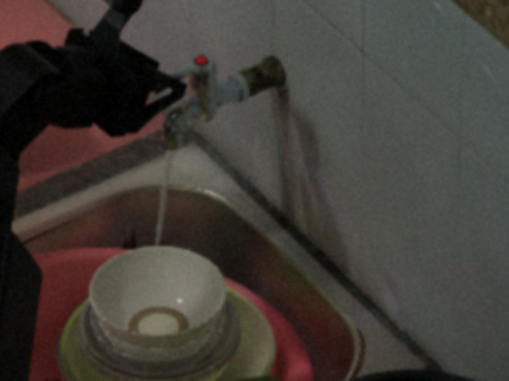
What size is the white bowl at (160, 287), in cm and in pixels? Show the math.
True size ≈ 13.3 cm
Edge pixels: (89, 297), (225, 297)
Size in the image = 225 - 89 = 136 px
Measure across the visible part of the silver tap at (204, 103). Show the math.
True size ≈ 13.8 cm
Edge pixels: (161, 129), (279, 59)
Size in the image = √((279 - 161)² + (129 - 59)²) = 137 px
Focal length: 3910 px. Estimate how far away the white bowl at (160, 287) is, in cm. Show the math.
Depth = focal length × true size / size in the image = 3910 × 13.3 / 136 = 382.4 cm
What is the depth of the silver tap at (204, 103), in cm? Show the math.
Depth = focal length × true size / size in the image = 3910 × 13.8 / 137 = 393.9 cm
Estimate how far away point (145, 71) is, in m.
3.654
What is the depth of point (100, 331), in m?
3.830
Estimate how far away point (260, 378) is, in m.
3.690
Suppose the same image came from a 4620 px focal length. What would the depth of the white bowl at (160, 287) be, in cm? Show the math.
Depth = focal length × true size / size in the image = 4620 × 13.3 / 136 = 451.8 cm
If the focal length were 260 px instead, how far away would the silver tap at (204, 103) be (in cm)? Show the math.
Depth = focal length × true size / size in the image = 260 × 13.8 / 137 = 26.2 cm
